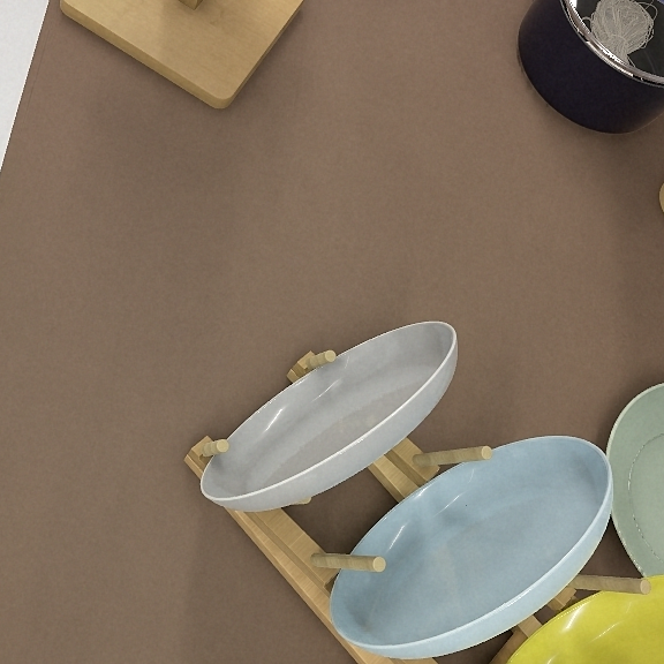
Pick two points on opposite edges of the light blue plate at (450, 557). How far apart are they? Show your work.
Real span ≈ 18.0 cm
Edges: (341, 635), (610, 466)
Span in the image = √((610 - 341)² + (635 - 466)²) = 318 px
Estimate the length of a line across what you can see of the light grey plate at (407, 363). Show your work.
Real span ≈ 17.6 cm
Edges: (213, 502), (457, 340)
Span in the image = √((457 - 213)² + (502 - 340)²) = 293 px
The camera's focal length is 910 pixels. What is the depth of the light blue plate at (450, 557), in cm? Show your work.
Depth = focal length × real span / span in the image = 910 × 18.0 / 318 = 51.5 cm
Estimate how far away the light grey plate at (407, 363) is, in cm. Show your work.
Depth = focal length × real span / span in the image = 910 × 17.6 / 293 = 54.7 cm
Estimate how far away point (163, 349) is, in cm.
65.2
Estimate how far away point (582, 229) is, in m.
0.815
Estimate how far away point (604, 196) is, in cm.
83.9
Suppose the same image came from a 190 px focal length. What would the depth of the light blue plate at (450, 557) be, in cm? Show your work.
Depth = focal length × real span / span in the image = 190 × 18.0 / 318 = 10.8 cm
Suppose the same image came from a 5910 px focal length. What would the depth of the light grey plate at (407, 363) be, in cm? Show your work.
Depth = focal length × real span / span in the image = 5910 × 17.6 / 293 = 355.0 cm
